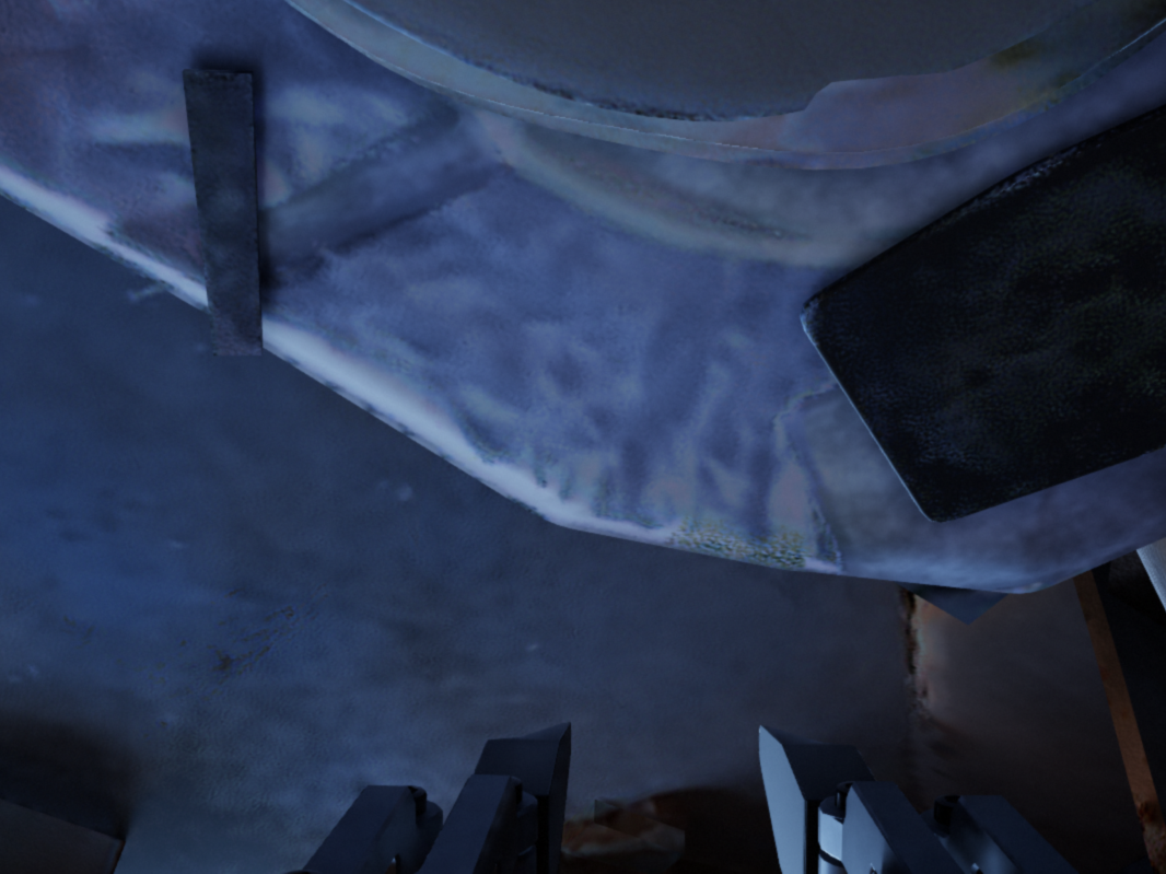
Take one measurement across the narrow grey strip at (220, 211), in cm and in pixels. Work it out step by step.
Real size ≈ 1.9 cm
Edge pixels: (198, 213), (258, 210)
Size in pixels = √((258 − 198)² + (213 − 210)²) = 60 px
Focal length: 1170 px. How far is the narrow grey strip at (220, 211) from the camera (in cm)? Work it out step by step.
Distance = focal length × real size / size in pixels = 1170 × 1.9 / 60 = 37.0 cm
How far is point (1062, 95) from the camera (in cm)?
32.7
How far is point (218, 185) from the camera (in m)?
0.354
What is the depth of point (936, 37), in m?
0.310
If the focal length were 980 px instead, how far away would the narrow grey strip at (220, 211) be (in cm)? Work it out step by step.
Distance = focal length × real size / size in pixels = 980 × 1.9 / 60 = 31.0 cm
